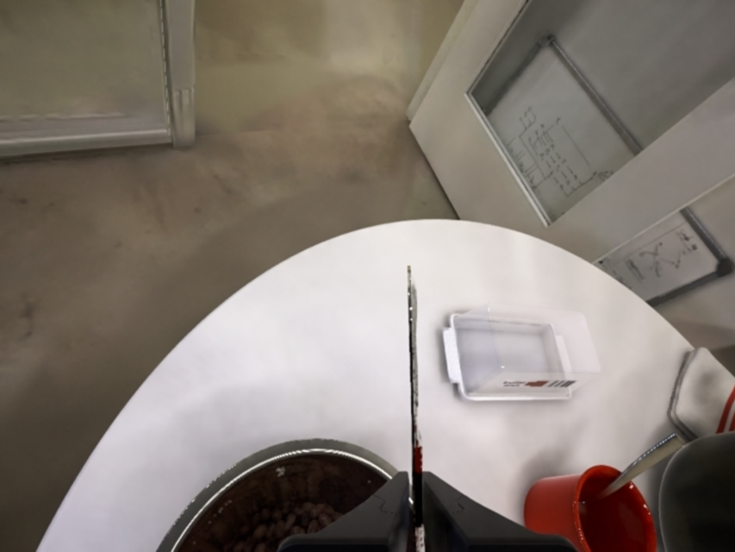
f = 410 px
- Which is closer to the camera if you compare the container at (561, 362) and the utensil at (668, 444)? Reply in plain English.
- Looking at the container at (561, 362) and the utensil at (668, 444), what sits nearer the lens is the utensil.
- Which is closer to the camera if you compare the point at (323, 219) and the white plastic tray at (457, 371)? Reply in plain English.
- Looking at the point at (323, 219) and the white plastic tray at (457, 371), what sits nearer the lens is the white plastic tray at (457, 371).
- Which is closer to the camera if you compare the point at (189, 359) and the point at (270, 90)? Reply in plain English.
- Looking at the point at (189, 359) and the point at (270, 90), what sits nearer the lens is the point at (189, 359).
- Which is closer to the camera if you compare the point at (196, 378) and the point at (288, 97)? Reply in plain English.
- Looking at the point at (196, 378) and the point at (288, 97), what sits nearer the lens is the point at (196, 378).
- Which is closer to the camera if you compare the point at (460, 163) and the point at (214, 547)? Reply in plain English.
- Looking at the point at (460, 163) and the point at (214, 547), what sits nearer the lens is the point at (214, 547).
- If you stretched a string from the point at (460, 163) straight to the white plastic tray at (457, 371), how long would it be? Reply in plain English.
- As the crow flies, the point at (460, 163) to the white plastic tray at (457, 371) is 127.9 cm.
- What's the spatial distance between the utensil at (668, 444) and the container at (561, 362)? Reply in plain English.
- In the real scene, the utensil at (668, 444) and the container at (561, 362) are separated by 11.2 cm, point to point.
